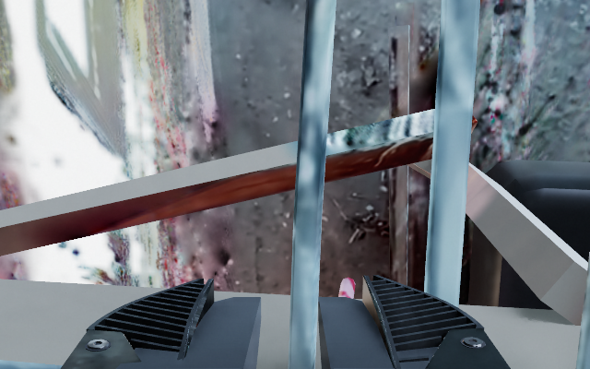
> Tell me the along-axis distance from the gripper's tips to the drying rack at (132, 200). In centimeters, please.
The drying rack at (132, 200): 16.3 centimeters.
> Tell me the along-axis distance from the gripper's tips to the grey rod at (312, 166). In centimeters, please.
The grey rod at (312, 166): 2.0 centimeters.
> Tell me the along-axis distance from the gripper's tips to the surface at (64, 323). In centimeters, please.
The surface at (64, 323): 7.3 centimeters.
> Tell me the along-axis distance from the gripper's tips to the surface at (110, 201). In centimeters, please.
The surface at (110, 201): 15.7 centimeters.
> Tell me the along-axis distance from the gripper's tips to the surface at (313, 1). In centimeters, please.
The surface at (313, 1): 2.0 centimeters.
> Across and up/down, how far is the surface at (64, 323) from where the TCP is pointing (centimeters)?
10.2 centimeters left and 3.6 centimeters down, roughly.
> What's the planar correction from the current tool axis to the drying rack at (132, 200) (centimeters)?
Translate 9.3 centimeters left and 0.1 centimeters up.
> Could you tell me the side and height adjustment to line the gripper up with the grey rod at (312, 166) (centimeters)?
Slide 0.8 centimeters right and 4.3 centimeters up.
